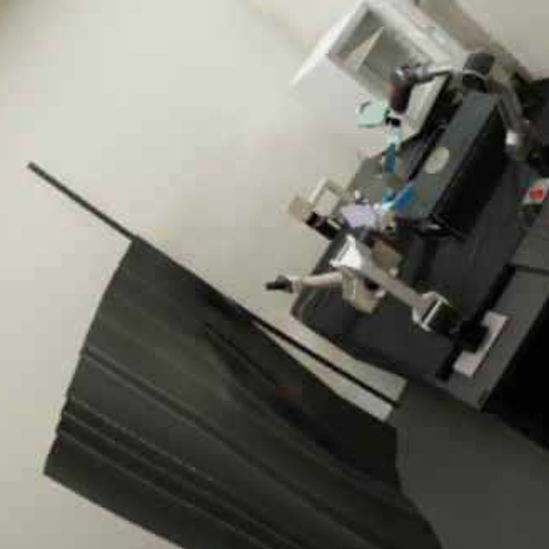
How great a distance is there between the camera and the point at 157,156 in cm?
269.1

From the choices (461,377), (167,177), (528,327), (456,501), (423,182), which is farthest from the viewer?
(167,177)

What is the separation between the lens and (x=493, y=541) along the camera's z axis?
1996 millimetres

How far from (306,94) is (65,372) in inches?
59.58

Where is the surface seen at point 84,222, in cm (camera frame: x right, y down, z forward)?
(-80.9, -20.9, 260.4)

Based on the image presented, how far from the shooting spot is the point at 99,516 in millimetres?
2638

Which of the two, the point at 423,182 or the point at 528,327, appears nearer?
the point at 528,327

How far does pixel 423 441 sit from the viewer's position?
269.1 cm

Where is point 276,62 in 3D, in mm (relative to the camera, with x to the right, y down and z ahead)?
(-5, -984, 2841)

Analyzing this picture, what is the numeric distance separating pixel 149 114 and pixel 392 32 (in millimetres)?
1113

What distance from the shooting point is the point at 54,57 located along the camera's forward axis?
2533 mm

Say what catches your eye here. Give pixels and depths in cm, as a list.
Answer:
- low platform [458,139]: 195.7 cm

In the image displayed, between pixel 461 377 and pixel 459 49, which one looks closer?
pixel 461 377

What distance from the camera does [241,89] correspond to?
2795 mm

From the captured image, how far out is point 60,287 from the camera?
258.0cm

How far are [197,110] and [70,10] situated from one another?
0.740 metres

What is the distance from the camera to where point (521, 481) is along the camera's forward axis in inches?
80.76

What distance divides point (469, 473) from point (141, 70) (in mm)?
2170
